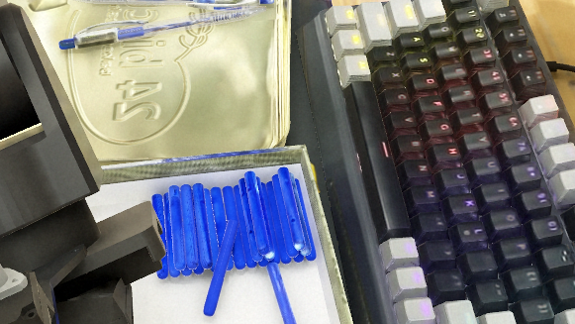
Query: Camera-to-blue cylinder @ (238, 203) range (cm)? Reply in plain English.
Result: 56.1 centimeters or so.
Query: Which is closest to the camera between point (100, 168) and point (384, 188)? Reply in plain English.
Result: That would be point (100, 168).
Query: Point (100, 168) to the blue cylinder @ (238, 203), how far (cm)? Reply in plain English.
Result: Close to 15.2 centimeters.
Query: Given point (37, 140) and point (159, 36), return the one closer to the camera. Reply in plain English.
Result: Point (37, 140) is closer.
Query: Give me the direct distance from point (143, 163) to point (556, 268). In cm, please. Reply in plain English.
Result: Roughly 22.9 centimeters.
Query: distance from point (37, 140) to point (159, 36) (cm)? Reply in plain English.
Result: It comes to 30.1 centimeters.
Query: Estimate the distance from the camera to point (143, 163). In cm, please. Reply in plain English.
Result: Point (143, 163) sits about 54.6 centimeters away.
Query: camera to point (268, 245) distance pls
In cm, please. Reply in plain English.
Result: Close to 53.0 centimeters.
